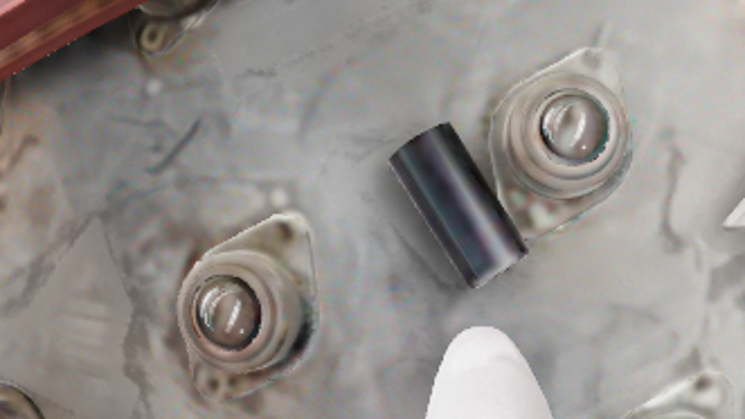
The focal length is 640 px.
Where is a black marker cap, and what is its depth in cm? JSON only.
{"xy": [428, 172], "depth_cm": 12.3}
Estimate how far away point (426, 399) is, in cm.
12.7
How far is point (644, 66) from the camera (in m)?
0.143
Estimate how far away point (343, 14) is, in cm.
14.6
